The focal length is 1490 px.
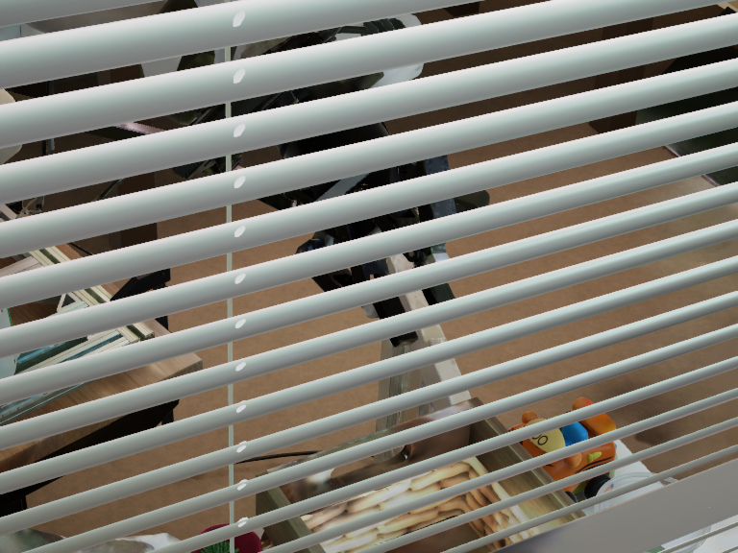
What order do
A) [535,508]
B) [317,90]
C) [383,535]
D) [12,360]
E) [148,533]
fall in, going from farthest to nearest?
[148,533], [12,360], [383,535], [535,508], [317,90]

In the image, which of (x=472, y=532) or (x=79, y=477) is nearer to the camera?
(x=472, y=532)

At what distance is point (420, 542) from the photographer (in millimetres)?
1197

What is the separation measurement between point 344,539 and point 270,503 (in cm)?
11.5

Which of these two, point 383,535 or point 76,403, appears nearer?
point 383,535

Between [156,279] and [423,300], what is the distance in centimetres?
46.7

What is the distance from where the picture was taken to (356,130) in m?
1.007

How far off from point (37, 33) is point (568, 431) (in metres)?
0.621

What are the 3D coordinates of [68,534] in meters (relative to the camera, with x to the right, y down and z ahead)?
(-0.551, 0.474, 2.740)

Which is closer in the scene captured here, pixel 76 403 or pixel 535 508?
pixel 535 508

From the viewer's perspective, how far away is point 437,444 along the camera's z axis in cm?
116.2

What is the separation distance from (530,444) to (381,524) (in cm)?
19.7

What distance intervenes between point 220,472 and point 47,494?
12.97 inches

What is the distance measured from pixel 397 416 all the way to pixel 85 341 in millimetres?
446

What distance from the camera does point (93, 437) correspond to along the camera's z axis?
1940 millimetres

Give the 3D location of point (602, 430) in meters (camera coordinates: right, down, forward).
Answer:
(0.208, 0.138, 1.332)

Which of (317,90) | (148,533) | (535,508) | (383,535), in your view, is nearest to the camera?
(317,90)

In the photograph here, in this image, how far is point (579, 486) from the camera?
1.339 metres

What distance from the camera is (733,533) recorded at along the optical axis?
1.614 m

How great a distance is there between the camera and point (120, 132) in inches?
82.03

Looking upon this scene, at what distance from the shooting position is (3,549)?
0.975 metres

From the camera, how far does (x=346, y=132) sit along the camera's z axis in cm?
100.3

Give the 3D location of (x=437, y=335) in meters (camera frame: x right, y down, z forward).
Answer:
(0.078, 0.068, 1.705)
